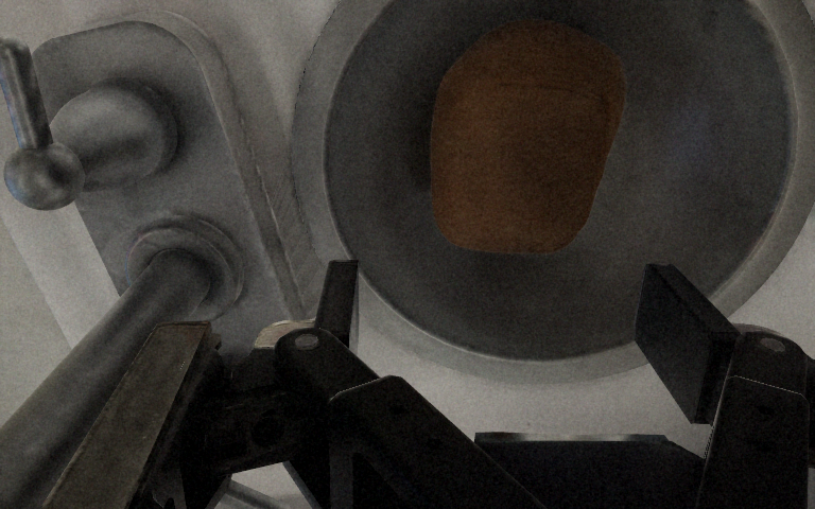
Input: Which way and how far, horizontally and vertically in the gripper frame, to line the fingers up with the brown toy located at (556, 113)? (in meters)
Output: right: 0.021; up: 0.037
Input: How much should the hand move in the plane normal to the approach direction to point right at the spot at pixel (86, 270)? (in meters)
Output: left: 0.139; down: 0.027
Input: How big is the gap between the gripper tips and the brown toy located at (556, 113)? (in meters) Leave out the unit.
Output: 0.053
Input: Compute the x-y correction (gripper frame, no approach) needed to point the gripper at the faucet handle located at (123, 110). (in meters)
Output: left: 0.099; up: 0.040
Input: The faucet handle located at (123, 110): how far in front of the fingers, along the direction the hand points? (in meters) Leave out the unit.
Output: 0.025
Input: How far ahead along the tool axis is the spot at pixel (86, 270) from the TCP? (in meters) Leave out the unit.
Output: 0.066
